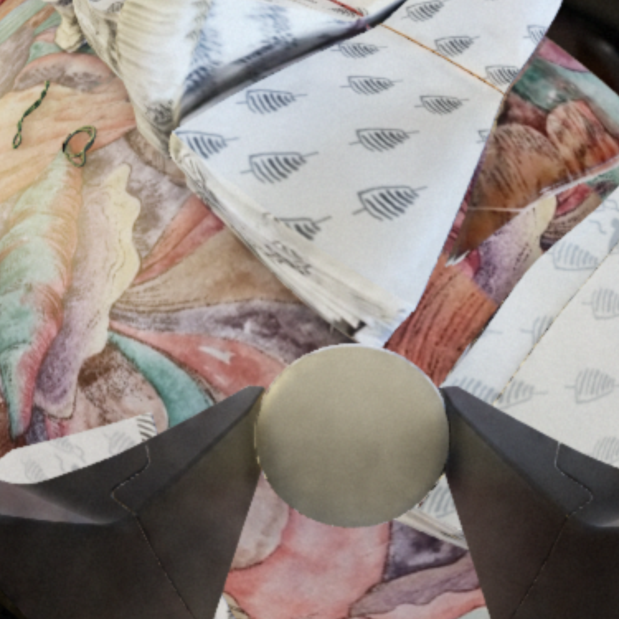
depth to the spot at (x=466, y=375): 14.2 cm.
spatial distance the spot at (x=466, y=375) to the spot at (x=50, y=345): 20.5 cm.
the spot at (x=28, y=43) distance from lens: 23.2 cm.
